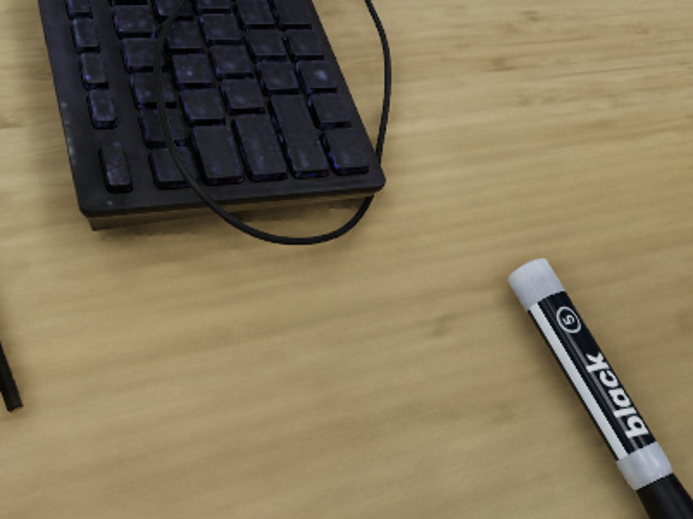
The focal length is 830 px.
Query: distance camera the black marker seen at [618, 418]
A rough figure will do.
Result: 13 inches
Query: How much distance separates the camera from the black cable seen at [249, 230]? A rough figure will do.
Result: 12 inches
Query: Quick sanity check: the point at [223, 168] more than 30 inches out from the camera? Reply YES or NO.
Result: NO
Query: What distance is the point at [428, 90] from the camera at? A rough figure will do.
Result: 16 inches
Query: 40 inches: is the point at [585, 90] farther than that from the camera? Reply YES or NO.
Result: NO
